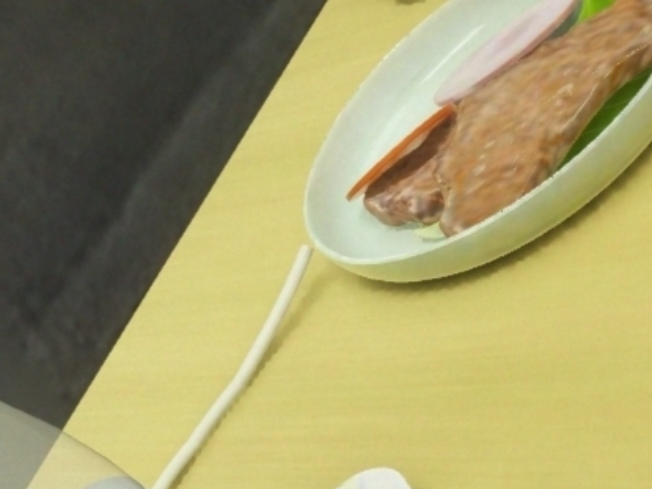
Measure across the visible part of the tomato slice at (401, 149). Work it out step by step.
True size ≈ 6.7 cm
Edges: (345, 198), (454, 105)
Apparent size = √((454 - 345)² + (198 - 105)²) = 143 px
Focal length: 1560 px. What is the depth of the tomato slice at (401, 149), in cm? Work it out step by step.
Depth = focal length · true size / apparent size = 1560 · 6.7 / 143 = 73.1 cm
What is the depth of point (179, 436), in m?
0.79
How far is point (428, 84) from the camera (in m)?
0.83
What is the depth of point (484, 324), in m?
0.67
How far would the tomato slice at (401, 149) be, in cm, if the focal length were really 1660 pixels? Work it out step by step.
Depth = focal length · true size / apparent size = 1660 · 6.7 / 143 = 77.8 cm
